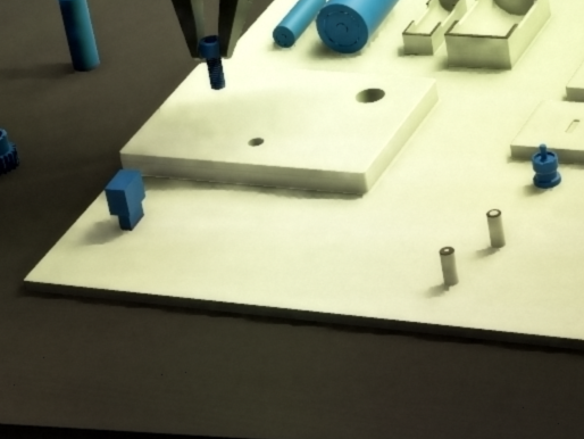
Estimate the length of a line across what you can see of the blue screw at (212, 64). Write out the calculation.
True span: about 2.9 cm
Edges: (208, 36), (216, 89)
Apparent span = sqrt((216 - 208)^2 + (89 - 36)^2) = 54 px
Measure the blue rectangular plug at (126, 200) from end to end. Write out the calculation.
True span: about 3.3 cm
Edges: (120, 169), (132, 230)
Apparent span = sqrt((132 - 120)^2 + (230 - 169)^2) = 62 px
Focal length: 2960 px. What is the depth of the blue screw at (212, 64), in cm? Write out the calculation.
Depth = focal length * true span / apparent span = 2960 * 2.9 / 54 = 159.0 cm
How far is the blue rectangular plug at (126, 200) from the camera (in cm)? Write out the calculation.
Depth = focal length * true span / apparent span = 2960 * 3.3 / 62 = 157.5 cm
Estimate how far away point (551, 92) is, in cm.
164.3
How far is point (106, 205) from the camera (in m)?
1.61
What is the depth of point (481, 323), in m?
1.45
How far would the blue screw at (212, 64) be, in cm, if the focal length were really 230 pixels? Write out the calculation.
Depth = focal length * true span / apparent span = 230 * 2.9 / 54 = 12.4 cm
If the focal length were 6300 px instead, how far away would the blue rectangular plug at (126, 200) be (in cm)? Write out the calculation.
Depth = focal length * true span / apparent span = 6300 * 3.3 / 62 = 335.3 cm
